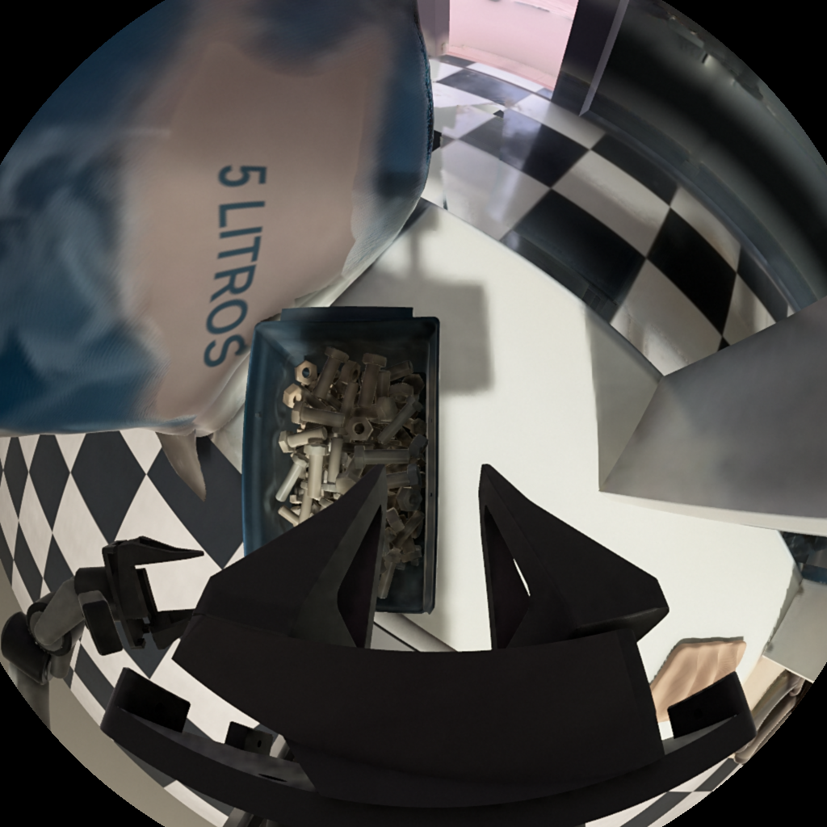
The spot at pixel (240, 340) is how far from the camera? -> 6.6 inches
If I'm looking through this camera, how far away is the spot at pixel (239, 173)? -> 4.2 inches
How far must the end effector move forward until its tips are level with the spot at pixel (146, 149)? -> 0.3 inches
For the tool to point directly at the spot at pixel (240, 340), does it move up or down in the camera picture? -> up
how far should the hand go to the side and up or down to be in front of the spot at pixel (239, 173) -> left by 3.4 inches; up by 4.6 inches
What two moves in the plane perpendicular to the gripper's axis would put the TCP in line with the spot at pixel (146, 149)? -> left by 4.1 inches; up by 5.1 inches
